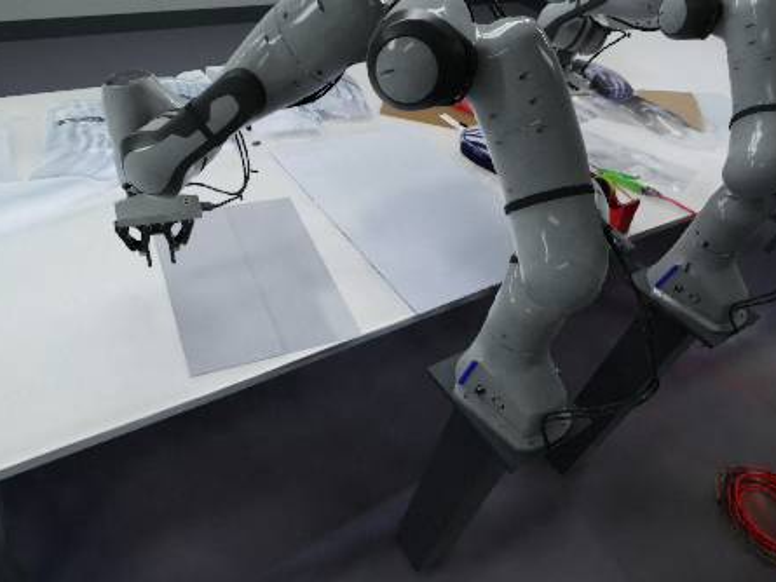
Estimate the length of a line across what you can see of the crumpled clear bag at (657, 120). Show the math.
Physical size: about 37.4 cm
Opposite edges: (615, 99), (712, 147)
Size in pixels = sqrt((712 - 615)^2 + (147 - 99)^2) = 108 px
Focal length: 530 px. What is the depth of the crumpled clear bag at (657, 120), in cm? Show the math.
Depth = focal length * physical size / size in pixels = 530 * 37.4 / 108 = 183.5 cm
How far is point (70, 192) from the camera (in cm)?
120.0
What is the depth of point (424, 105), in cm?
58.7
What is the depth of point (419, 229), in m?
1.28
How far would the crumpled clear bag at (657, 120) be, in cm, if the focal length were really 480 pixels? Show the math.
Depth = focal length * physical size / size in pixels = 480 * 37.4 / 108 = 166.2 cm
